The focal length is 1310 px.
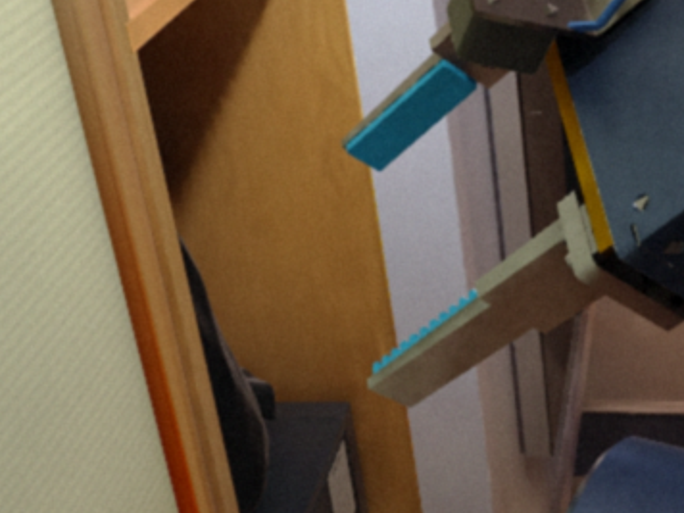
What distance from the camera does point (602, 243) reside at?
312 mm

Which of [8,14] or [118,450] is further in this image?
[118,450]

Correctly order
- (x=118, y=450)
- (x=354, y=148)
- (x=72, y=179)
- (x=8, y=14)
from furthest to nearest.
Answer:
(x=118, y=450) > (x=72, y=179) > (x=8, y=14) > (x=354, y=148)

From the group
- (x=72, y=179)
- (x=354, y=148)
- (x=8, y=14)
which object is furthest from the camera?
(x=72, y=179)

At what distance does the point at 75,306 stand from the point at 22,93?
0.106 metres

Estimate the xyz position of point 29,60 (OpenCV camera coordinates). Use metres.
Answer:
(-0.138, -0.087, 0.586)

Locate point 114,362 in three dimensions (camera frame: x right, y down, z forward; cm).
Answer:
(-11.4, 5.3, 66.2)

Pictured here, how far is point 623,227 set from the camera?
0.303 metres

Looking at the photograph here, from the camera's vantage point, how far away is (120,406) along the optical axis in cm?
66.7

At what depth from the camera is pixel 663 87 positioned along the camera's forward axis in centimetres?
31.1

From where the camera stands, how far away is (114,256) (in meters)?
0.663

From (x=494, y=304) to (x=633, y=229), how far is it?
5.8 centimetres

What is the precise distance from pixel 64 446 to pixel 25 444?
3.5 cm

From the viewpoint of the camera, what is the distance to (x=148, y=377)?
0.695 metres

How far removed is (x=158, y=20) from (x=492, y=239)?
2.706ft

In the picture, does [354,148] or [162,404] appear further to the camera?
[162,404]

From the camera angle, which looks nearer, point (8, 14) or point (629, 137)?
point (629, 137)

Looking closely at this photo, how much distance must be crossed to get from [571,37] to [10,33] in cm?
30.4

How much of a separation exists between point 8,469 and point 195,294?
27.16 inches

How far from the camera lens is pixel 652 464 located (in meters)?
0.253

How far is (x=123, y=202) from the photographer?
0.649 m

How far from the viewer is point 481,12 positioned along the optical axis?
1.075ft

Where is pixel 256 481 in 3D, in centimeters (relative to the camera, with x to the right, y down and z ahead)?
(-8.5, 22.3, 130.7)
